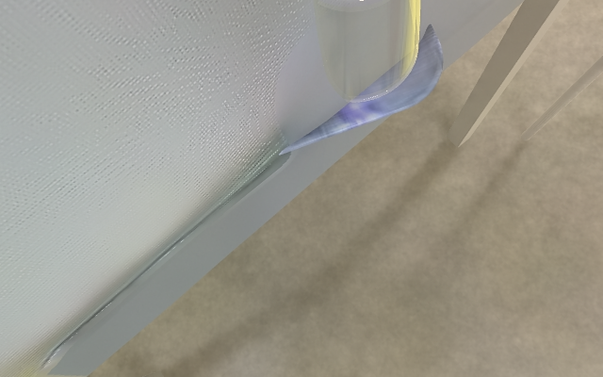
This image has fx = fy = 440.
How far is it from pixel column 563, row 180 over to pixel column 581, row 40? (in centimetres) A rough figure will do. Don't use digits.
thirty-six centimetres
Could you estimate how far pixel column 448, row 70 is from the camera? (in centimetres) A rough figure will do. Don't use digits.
one hundred eight centimetres
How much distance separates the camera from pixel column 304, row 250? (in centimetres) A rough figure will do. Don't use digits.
one hundred one centimetres
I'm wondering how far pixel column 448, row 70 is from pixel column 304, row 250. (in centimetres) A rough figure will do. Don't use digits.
fifty-seven centimetres
